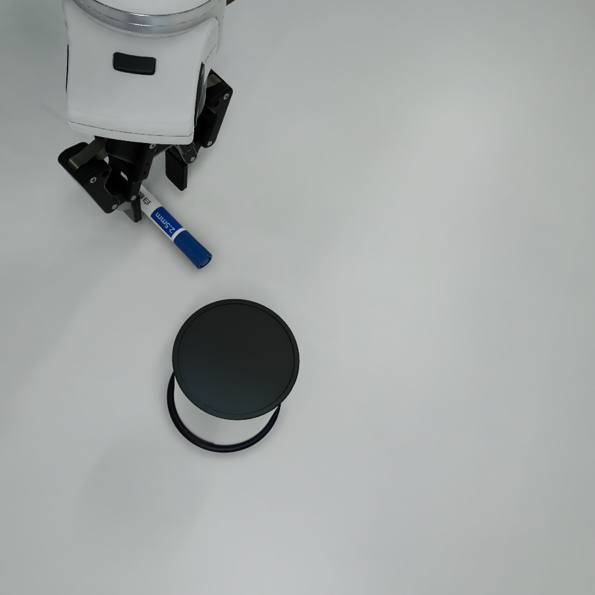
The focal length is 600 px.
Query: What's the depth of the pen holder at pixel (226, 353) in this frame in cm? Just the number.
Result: 39.4
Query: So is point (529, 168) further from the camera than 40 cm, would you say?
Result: yes
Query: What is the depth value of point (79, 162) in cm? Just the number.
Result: 40.3
